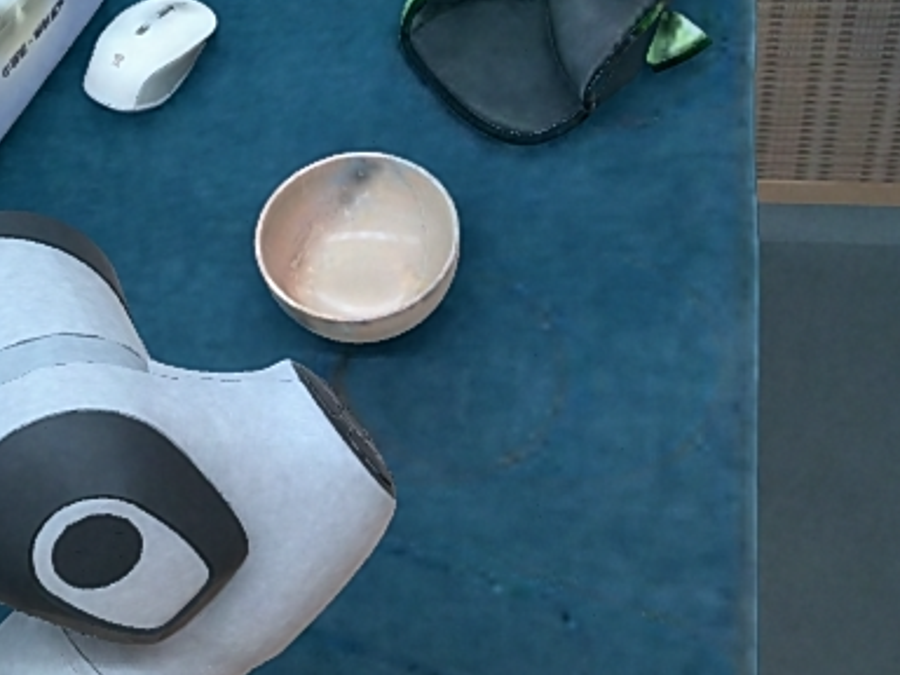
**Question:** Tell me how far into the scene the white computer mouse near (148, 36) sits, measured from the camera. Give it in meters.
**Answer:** About 1.3 m.

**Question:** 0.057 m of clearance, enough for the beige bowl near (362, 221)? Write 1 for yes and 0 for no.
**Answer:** 0

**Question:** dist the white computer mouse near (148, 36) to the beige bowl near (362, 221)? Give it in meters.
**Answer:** About 0.2 m.

